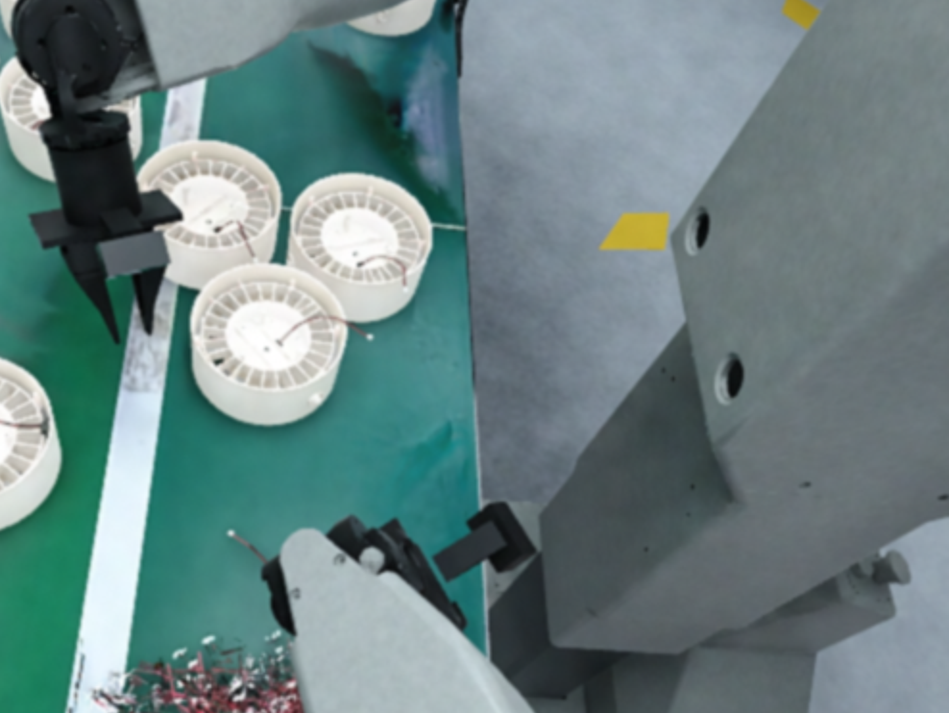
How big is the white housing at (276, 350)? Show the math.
Actual span: about 15.1 cm
Opposite edges: (200, 292), (330, 392)
Apparent span = sqrt((330 - 200)^2 + (392 - 292)^2) = 164 px
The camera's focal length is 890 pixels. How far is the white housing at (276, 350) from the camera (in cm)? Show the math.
Depth = focal length * actual span / apparent span = 890 * 15.1 / 164 = 81.9 cm
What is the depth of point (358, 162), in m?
1.01
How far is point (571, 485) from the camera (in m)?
0.96
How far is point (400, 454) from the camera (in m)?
0.84
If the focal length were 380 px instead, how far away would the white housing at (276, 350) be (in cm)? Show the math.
Depth = focal length * actual span / apparent span = 380 * 15.1 / 164 = 35.0 cm
